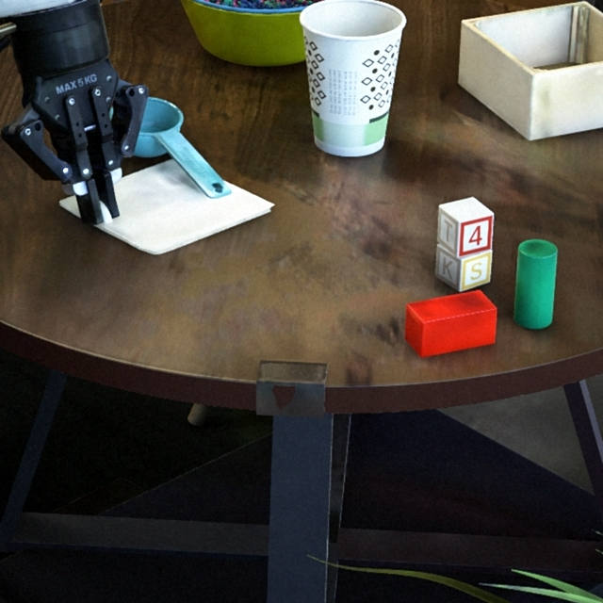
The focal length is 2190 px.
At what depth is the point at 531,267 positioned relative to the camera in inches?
62.40

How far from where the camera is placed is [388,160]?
1854 millimetres

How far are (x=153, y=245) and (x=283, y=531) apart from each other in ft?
0.855

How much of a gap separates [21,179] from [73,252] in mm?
138

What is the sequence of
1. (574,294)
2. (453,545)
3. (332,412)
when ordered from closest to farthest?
(332,412) < (574,294) < (453,545)

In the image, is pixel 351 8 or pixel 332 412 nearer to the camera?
pixel 332 412

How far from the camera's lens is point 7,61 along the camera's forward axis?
2.025 metres

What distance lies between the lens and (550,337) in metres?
1.601

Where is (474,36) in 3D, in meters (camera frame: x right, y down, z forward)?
(0.153, -0.235, 1.945)

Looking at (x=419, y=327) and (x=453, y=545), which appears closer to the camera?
(x=419, y=327)

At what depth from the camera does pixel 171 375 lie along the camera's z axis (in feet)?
5.096

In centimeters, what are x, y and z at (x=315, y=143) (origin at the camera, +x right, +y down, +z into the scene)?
(1.2, -13.5, 188.1)

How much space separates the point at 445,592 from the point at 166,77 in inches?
21.17

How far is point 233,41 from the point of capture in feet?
6.537

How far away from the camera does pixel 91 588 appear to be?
2017mm

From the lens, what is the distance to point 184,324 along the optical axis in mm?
1610

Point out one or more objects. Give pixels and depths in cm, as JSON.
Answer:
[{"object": "white paper towel", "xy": [154, 228], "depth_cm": 173.1}, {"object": "number block", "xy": [470, 231], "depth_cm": 163.7}, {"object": "white paper cup", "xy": [361, 96], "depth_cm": 182.5}, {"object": "bowl", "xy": [255, 46], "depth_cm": 199.0}, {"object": "red block", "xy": [428, 334], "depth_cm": 156.4}, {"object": "letter block", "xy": [451, 266], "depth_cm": 165.5}]

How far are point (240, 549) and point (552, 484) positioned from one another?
0.335m
